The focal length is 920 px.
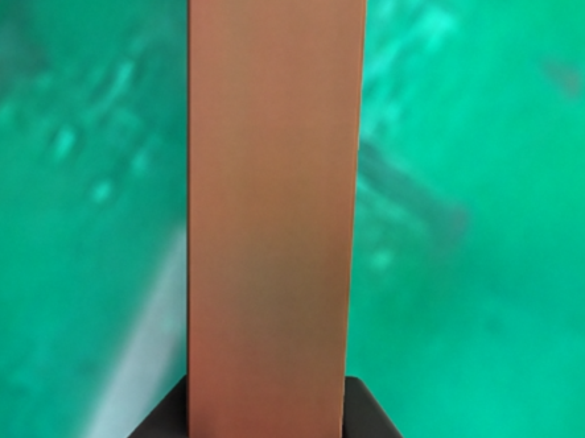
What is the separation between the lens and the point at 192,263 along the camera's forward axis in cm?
8.5

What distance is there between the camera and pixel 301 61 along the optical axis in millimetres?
79

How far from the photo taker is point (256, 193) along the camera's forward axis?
8.2 cm

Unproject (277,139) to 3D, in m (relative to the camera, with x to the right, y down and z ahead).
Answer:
(-0.001, -0.007, 0.081)

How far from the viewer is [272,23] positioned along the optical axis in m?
0.078

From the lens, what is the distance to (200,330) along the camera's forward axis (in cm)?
8.7

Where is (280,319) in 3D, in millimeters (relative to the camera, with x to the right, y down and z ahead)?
(-1, 9, 86)

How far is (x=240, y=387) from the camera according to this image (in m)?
0.089

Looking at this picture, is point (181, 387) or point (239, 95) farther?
point (181, 387)

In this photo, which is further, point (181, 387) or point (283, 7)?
point (181, 387)

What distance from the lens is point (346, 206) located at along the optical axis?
3.25 inches

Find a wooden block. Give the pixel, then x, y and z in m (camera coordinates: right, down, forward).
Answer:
(270, 9), at (-0.002, -0.018, 0.077)

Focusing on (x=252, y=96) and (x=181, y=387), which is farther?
(x=181, y=387)

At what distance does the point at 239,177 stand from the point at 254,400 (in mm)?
22

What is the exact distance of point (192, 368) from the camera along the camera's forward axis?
0.088m

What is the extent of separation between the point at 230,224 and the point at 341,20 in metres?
0.021
